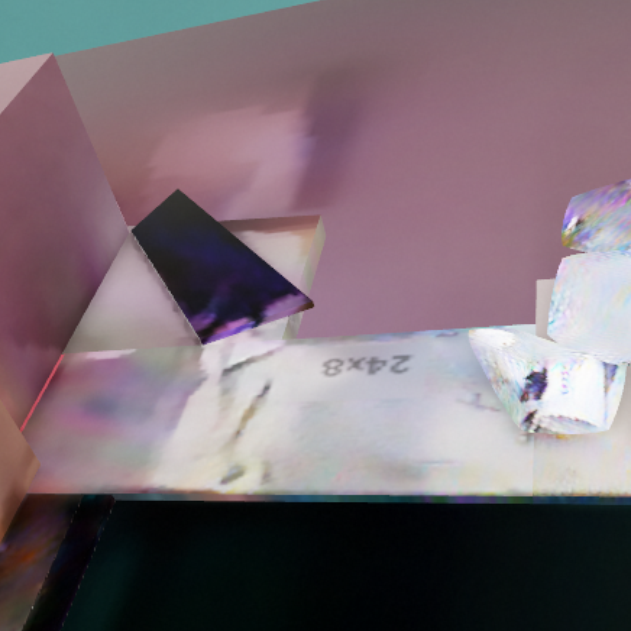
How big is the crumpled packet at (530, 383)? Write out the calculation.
Real span: about 11.4 cm
Opposite edges: (482, 368), (616, 410)
Apparent span = sqrt((616 - 482)^2 + (410 - 368)^2) = 140 px
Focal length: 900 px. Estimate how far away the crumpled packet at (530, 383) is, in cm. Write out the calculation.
Distance = focal length * real span / apparent span = 900 * 11.4 / 140 = 73.3 cm
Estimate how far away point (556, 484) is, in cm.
66.9
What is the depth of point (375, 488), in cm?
71.7
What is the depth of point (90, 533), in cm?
77.6
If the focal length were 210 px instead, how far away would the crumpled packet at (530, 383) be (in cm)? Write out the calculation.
Distance = focal length * real span / apparent span = 210 * 11.4 / 140 = 17.1 cm
